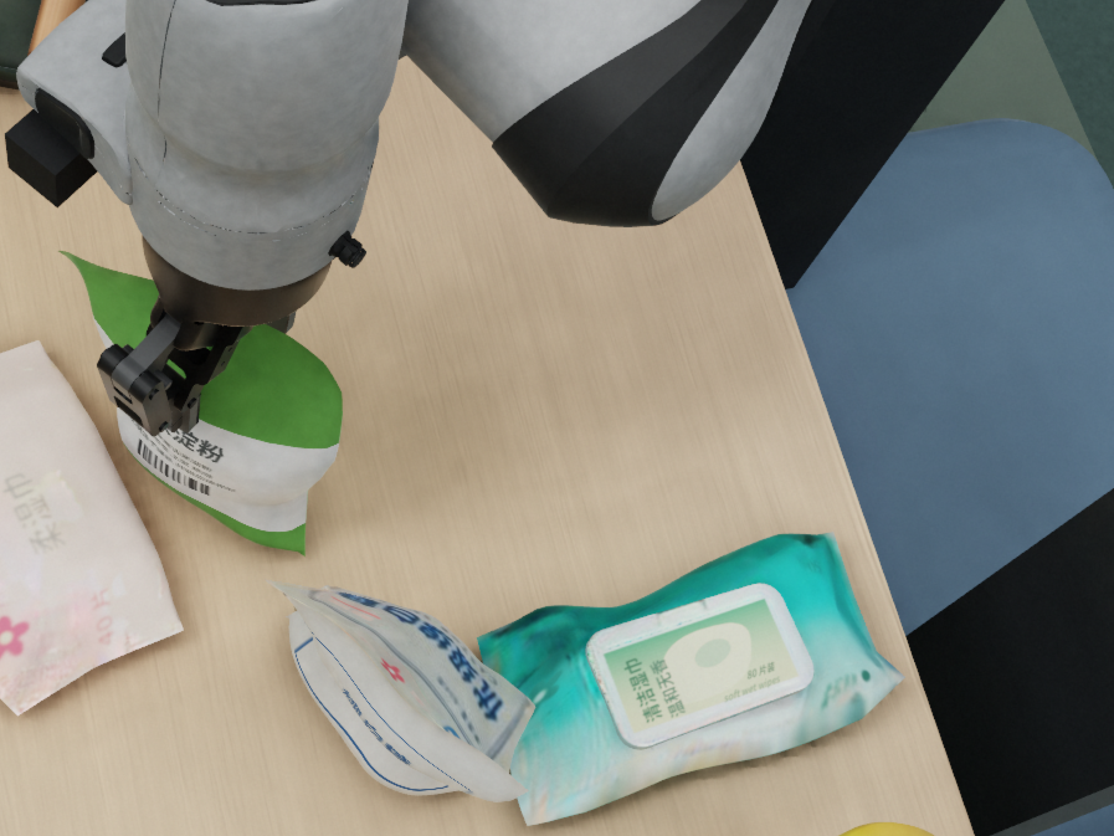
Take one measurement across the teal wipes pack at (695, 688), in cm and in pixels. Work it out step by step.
True span ≈ 9.3 cm
Opposite edges: (664, 586), (719, 764)
Span in pixels = √((719 - 664)² + (764 - 586)²) = 186 px
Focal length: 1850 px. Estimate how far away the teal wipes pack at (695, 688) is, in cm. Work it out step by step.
Depth = focal length × true span / span in pixels = 1850 × 9.3 / 186 = 92.5 cm
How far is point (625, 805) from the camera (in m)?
0.938
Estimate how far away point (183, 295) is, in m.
0.701
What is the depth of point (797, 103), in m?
1.284
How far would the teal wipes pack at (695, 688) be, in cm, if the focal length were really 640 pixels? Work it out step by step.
Depth = focal length × true span / span in pixels = 640 × 9.3 / 186 = 32.0 cm
